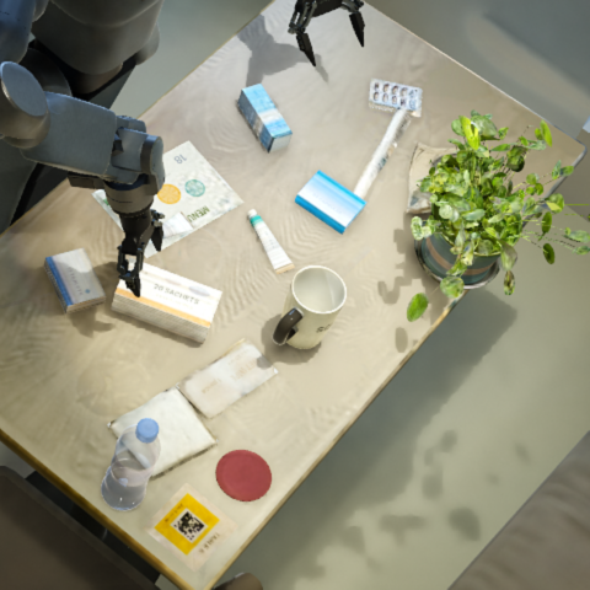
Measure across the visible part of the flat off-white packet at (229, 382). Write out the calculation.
True size ≈ 7.6 cm
Edge pixels: (213, 360), (240, 398)
Size in the image = √((240 − 213)² + (398 − 360)²) = 47 px
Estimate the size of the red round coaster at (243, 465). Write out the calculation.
True size ≈ 9.0 cm
Edge pixels: (215, 475), (271, 475)
Size in the image = 271 − 215 = 56 px
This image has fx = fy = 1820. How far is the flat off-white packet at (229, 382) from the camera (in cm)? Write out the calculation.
Distance from the camera = focal length × true size ÷ size in the image = 1820 × 7.6 ÷ 47 = 294.3 cm
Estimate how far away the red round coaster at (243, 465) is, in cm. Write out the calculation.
Distance from the camera = focal length × true size ÷ size in the image = 1820 × 9.0 ÷ 56 = 292.5 cm
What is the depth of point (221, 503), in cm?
281.4
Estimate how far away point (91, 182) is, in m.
2.752
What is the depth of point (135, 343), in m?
2.940
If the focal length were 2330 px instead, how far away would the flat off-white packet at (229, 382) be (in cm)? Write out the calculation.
Distance from the camera = focal length × true size ÷ size in the image = 2330 × 7.6 ÷ 47 = 376.8 cm
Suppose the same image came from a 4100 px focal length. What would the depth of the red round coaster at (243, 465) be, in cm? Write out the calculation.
Distance from the camera = focal length × true size ÷ size in the image = 4100 × 9.0 ÷ 56 = 658.9 cm
